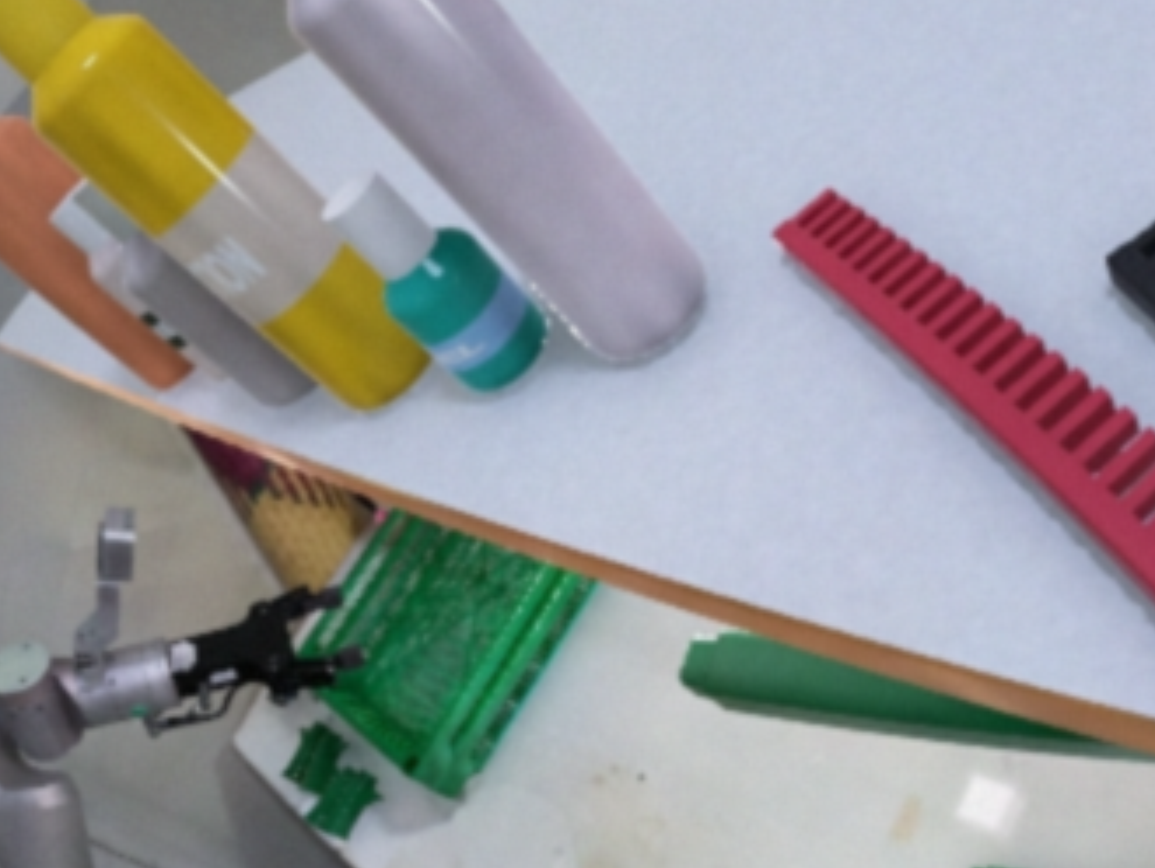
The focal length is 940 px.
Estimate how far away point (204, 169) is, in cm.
19.2
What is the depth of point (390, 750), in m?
0.82
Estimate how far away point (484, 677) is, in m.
0.81
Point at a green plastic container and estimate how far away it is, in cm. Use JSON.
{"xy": [498, 687], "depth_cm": 82.6}
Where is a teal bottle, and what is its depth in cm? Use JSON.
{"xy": [484, 351], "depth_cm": 19.7}
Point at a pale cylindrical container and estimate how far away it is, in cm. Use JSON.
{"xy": [607, 250], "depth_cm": 16.4}
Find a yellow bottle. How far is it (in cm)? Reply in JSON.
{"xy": [134, 162], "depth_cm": 18.5}
